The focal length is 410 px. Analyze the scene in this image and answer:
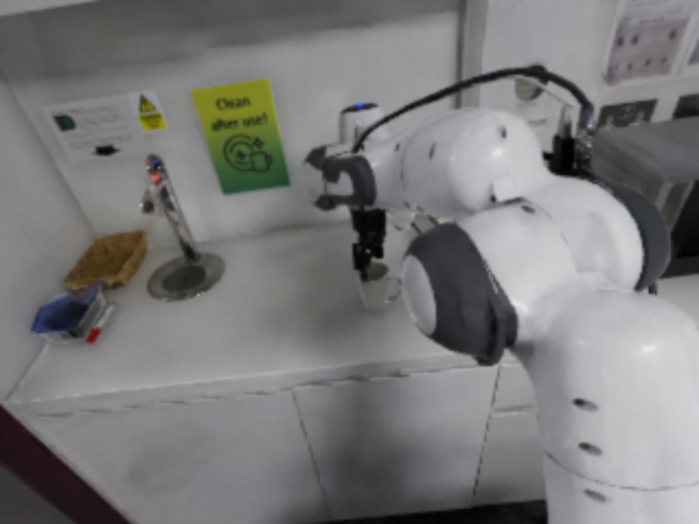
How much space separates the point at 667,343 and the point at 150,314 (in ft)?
3.51

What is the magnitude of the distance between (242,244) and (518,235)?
1.07m

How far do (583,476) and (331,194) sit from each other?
1.454 feet

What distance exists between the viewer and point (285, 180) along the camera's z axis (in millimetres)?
1222

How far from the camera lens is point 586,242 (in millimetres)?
309

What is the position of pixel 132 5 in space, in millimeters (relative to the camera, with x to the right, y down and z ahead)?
(-487, -559, 965)

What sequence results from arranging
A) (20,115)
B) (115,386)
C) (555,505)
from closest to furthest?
(555,505)
(115,386)
(20,115)

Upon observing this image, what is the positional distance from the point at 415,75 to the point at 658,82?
0.64 metres

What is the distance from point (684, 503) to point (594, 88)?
3.796 ft

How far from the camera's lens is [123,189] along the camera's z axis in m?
1.20

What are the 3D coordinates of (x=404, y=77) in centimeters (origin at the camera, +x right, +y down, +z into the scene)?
(13.3, -44.9, 109.1)

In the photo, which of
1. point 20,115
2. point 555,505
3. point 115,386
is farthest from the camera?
point 20,115

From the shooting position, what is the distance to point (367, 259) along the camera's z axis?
0.85 m

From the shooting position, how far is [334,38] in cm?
103.1

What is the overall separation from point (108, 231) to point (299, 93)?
727mm

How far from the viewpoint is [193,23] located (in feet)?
3.26

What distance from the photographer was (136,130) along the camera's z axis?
111.3 cm

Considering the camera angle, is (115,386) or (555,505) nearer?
(555,505)

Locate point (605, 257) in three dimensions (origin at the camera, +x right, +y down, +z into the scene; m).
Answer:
(0.187, 0.000, 0.310)

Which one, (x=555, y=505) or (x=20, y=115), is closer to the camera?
(x=555, y=505)

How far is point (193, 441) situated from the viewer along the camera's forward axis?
3.168ft

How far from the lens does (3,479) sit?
65.01 inches
